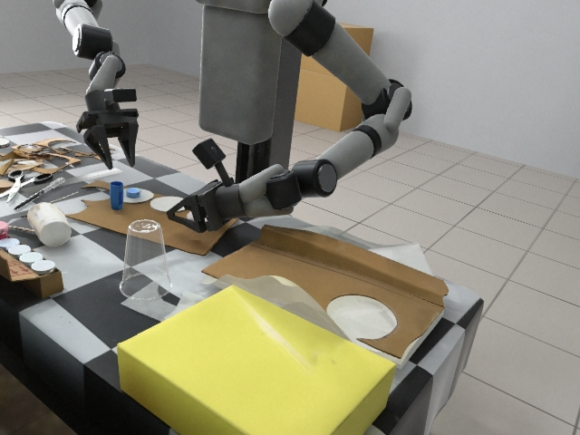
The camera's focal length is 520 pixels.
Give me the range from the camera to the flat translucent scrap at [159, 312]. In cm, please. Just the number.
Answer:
69.2
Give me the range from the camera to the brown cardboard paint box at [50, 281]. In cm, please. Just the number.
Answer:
69.3
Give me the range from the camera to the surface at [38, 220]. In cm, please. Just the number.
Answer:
80.2
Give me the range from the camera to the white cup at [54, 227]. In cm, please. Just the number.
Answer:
80.1
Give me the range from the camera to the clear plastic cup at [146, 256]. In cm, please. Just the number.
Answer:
69.5
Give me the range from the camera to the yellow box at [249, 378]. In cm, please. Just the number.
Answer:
51.9
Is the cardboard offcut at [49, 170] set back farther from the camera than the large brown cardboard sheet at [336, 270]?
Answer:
Yes
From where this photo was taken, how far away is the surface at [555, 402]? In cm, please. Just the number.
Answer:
126.7
